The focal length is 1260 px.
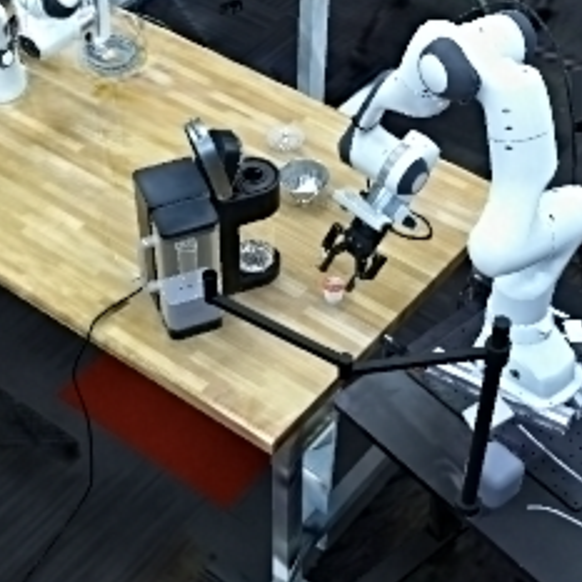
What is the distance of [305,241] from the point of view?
283.3cm

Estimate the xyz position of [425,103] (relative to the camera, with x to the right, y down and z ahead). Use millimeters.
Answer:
(243, -338, 2310)

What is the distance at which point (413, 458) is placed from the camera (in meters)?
2.410

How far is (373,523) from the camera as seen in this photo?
10.451 feet

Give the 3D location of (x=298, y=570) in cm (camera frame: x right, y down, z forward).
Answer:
(1.8, 66.6, 298.4)

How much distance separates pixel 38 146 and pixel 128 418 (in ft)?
2.623

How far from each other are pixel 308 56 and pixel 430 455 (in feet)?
5.756

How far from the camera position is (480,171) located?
4120 mm

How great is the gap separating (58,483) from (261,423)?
99.0cm

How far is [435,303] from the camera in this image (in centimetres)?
371.4

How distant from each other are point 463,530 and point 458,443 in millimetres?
731

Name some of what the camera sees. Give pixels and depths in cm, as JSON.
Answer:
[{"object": "black coffee maker", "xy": [248, 186], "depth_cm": 255.8}, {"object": "water tank lid", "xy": [193, 208], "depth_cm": 245.1}]

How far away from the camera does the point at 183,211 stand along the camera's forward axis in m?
2.446

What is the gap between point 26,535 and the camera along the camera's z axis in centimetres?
315.3

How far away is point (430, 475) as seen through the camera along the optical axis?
2.382 m
